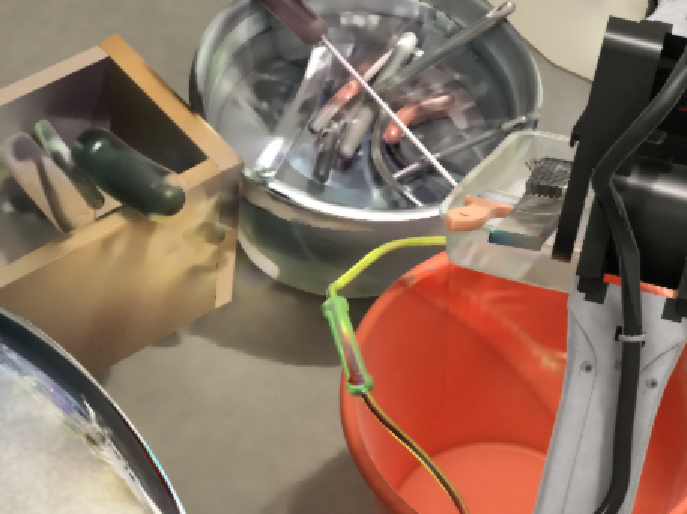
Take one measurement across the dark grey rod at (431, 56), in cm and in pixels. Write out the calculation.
True span ~ 14.9 cm
Opposite edges: (376, 92), (514, 4)
Span in the image = sqrt((514 - 376)**2 + (92 - 4)**2) = 164 px
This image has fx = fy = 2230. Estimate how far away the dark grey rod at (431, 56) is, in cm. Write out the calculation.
Distance = focal length * true span / span in the image = 2230 * 14.9 / 164 = 202.6 cm
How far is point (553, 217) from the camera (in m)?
1.416
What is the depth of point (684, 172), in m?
1.109
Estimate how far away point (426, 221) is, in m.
1.880
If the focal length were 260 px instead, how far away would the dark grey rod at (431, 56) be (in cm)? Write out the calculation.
Distance = focal length * true span / span in the image = 260 * 14.9 / 164 = 23.6 cm
